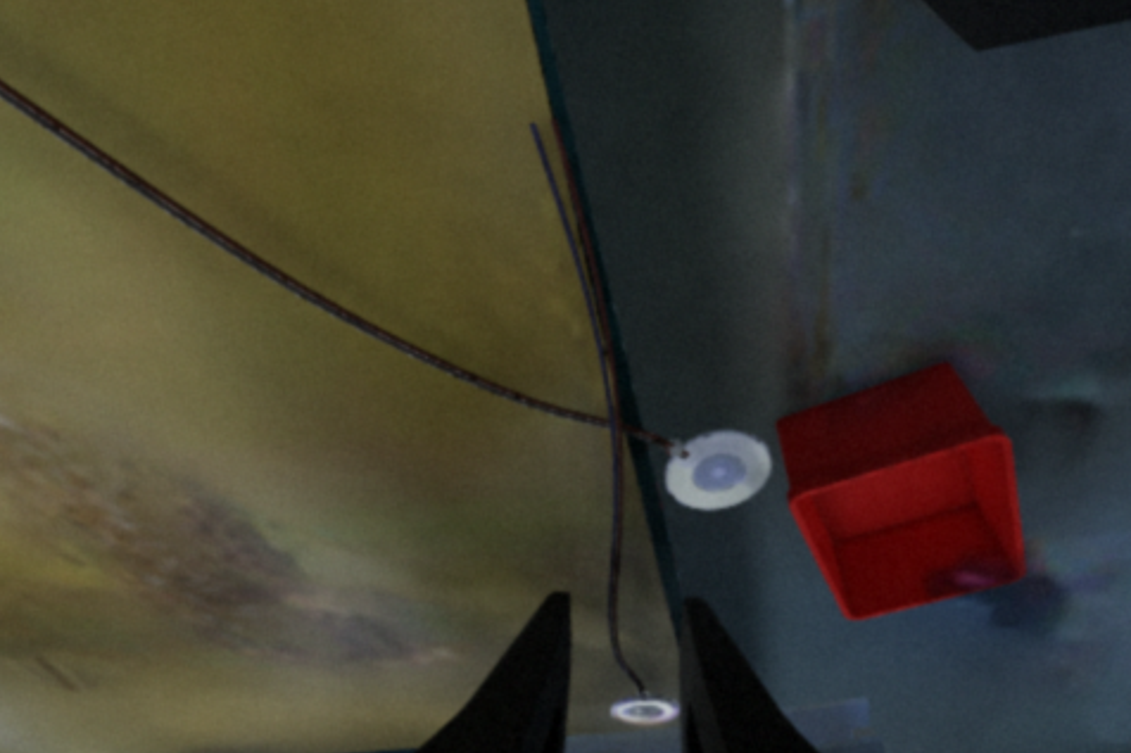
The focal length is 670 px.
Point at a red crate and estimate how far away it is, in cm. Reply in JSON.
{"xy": [896, 542], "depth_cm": 132.5}
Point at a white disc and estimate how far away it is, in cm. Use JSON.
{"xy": [640, 713], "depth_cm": 15.5}
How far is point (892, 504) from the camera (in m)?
1.306
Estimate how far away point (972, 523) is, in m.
1.282
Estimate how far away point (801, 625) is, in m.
1.640
